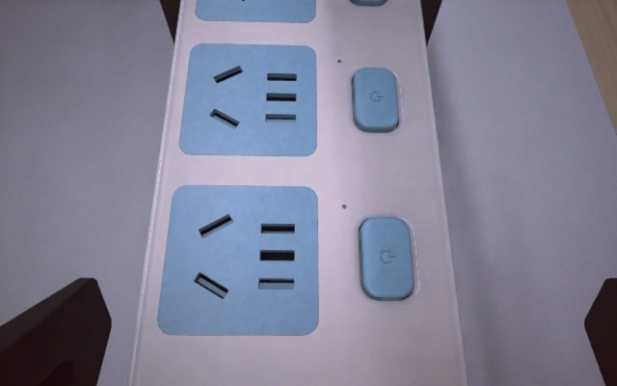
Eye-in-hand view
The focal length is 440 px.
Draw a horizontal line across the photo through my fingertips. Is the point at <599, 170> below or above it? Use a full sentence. The point at <599, 170> appears above the fingertips in the photo.
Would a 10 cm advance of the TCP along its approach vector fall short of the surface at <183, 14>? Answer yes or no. No.
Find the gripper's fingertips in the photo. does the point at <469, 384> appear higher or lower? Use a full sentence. The point at <469, 384> is lower in the photo.
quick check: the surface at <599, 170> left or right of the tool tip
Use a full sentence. To grasp the surface at <599, 170>, the jaws have to slide right.
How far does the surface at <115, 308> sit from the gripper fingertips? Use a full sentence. Right now, the surface at <115, 308> is 17.9 cm from the gripper tips.
